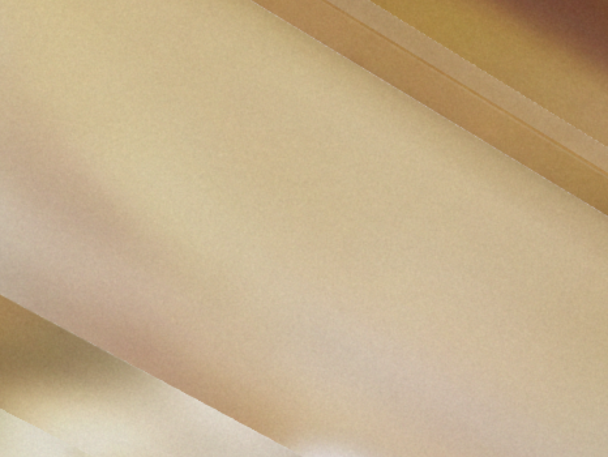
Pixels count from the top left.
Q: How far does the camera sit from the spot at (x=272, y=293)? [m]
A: 0.419 metres
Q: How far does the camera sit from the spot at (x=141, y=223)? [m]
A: 0.411 metres
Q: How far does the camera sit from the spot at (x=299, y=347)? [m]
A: 0.428 metres
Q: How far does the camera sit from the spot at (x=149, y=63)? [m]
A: 0.384 metres
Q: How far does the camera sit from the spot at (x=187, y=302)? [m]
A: 0.424 metres
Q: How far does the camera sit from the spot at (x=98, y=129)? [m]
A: 0.397 metres
